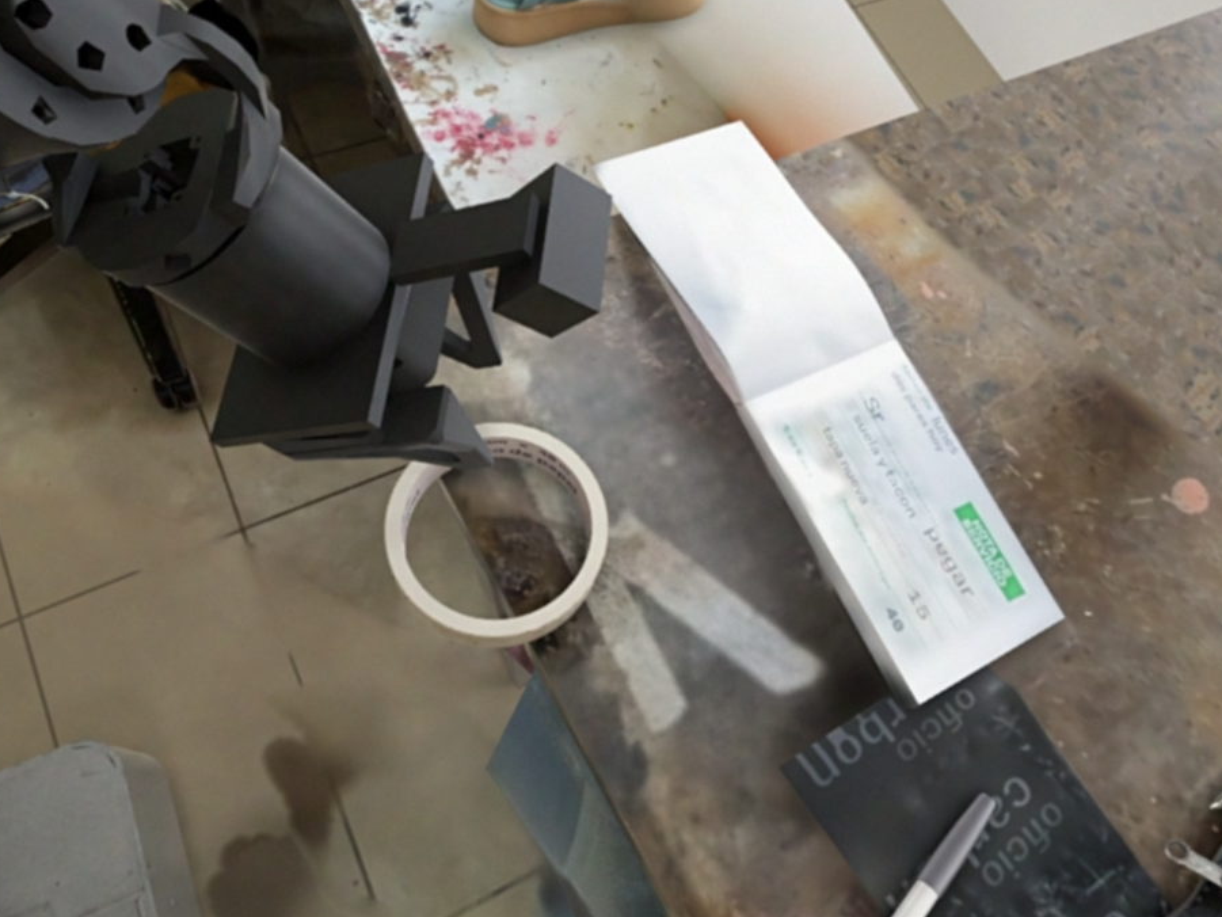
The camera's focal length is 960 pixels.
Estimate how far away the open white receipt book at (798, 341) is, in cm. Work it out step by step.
True size ≈ 32.3 cm
Edge pixels: (682, 138), (984, 664)
Size in the image = √((984 - 682)² + (664 - 138)²) = 607 px
Depth = focal length × true size / size in the image = 960 × 32.3 / 607 = 51.1 cm
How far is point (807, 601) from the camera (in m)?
0.46
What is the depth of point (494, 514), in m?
0.45
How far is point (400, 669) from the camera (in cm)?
147.3
